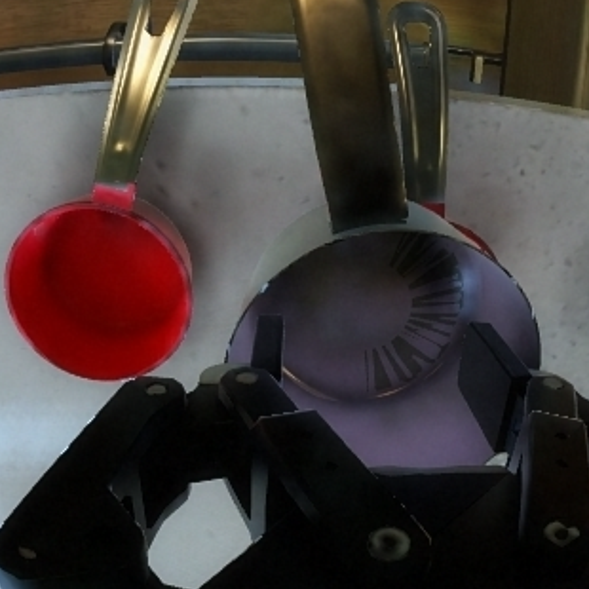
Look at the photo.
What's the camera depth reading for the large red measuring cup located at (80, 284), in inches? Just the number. 9.4
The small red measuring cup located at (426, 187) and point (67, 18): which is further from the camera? point (67, 18)
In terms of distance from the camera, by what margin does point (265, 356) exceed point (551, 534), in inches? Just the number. 2.6
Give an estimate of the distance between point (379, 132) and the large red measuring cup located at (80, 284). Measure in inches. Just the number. 6.3
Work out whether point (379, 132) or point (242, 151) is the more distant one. point (242, 151)
